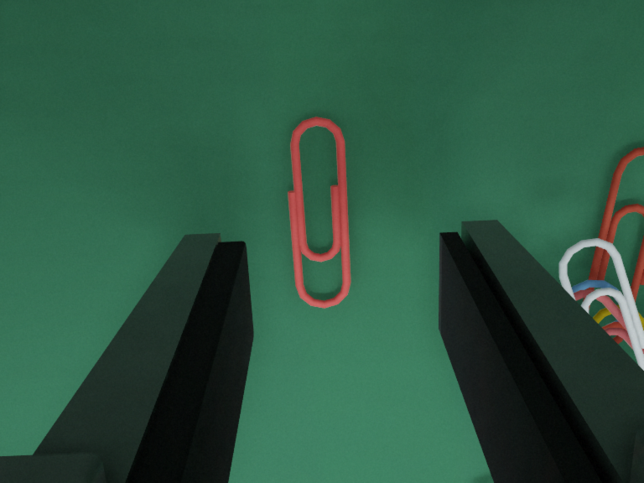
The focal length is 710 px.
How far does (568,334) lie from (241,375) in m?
0.032

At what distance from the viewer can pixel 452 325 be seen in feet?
0.244

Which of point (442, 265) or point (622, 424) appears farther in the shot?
point (442, 265)

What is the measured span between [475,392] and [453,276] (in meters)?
0.013

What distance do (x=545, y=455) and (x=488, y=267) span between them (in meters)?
0.028

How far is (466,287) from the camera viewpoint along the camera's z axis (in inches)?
2.59

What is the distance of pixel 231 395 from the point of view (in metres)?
0.064

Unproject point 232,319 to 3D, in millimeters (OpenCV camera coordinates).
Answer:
(-8, 7, 66)

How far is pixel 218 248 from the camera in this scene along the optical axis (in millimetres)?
78

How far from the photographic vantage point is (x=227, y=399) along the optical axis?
0.200 ft

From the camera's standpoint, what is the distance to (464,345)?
0.224 ft

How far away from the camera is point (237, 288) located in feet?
0.233

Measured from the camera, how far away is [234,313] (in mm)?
68

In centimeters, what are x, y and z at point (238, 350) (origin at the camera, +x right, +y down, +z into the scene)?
(-0.8, 1.1, 6.9)

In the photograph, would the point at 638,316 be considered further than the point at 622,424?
Yes

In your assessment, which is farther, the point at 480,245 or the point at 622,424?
the point at 480,245
